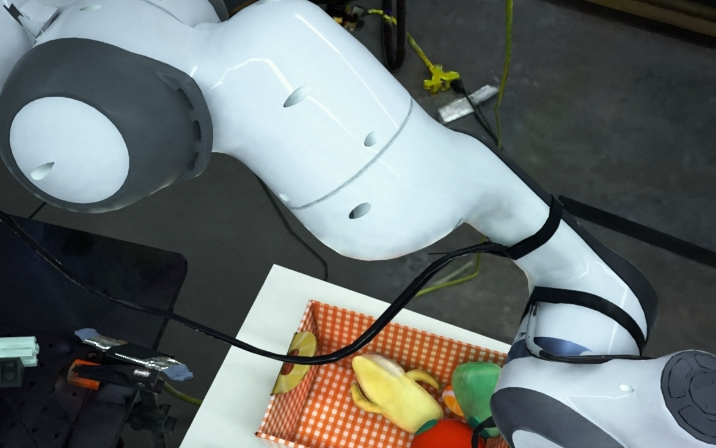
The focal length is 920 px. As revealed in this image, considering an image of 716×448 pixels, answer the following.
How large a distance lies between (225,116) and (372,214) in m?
0.108

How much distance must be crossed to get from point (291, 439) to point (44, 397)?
27.9cm

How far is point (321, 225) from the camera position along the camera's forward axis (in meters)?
0.586

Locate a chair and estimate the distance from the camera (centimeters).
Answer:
(387, 22), 261.5 centimeters

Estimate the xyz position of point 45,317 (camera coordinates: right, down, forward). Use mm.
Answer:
(-373, 112, 1094)

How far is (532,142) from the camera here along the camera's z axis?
2.400 metres

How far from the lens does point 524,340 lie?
69.6 centimetres

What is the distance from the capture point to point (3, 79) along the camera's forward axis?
0.570 meters

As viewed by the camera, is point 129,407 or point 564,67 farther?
point 564,67

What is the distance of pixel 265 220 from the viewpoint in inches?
86.55

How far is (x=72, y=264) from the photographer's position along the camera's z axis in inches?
44.98

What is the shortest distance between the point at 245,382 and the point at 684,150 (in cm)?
169.3

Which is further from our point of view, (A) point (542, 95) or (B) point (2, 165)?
(A) point (542, 95)

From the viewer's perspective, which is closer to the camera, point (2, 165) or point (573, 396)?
point (573, 396)

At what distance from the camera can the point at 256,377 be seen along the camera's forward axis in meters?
1.105

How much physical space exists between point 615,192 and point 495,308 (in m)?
0.491

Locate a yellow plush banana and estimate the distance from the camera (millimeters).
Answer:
(404, 411), 1031 millimeters

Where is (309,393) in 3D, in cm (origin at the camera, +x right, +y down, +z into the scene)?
(-5.8, 20.1, 108.5)

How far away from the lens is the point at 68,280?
3.699 feet
